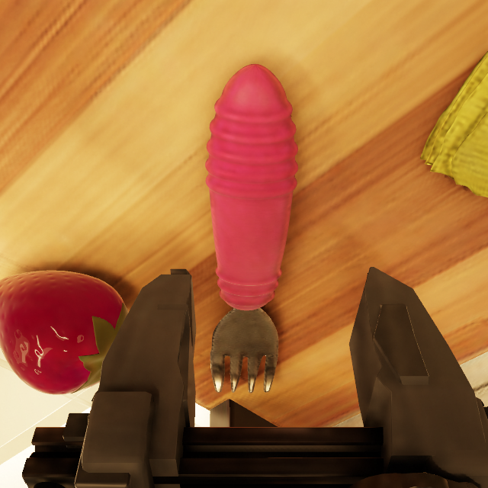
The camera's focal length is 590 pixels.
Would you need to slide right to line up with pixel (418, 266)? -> yep
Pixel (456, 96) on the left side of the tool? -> nope
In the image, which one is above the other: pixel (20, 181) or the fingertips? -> pixel (20, 181)
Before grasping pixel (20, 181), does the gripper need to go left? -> yep
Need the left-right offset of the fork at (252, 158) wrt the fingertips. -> left: 0.5 cm
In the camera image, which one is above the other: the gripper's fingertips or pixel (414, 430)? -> the gripper's fingertips
